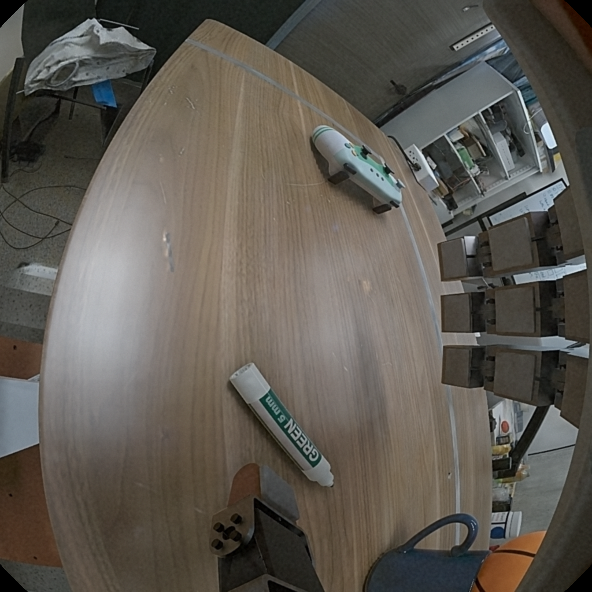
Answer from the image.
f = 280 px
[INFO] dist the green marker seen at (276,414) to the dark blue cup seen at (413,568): 0.20 m.
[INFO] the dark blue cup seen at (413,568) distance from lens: 0.14 m.
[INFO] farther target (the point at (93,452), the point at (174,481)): The point at (174,481).
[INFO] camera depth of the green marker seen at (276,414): 0.16 m.
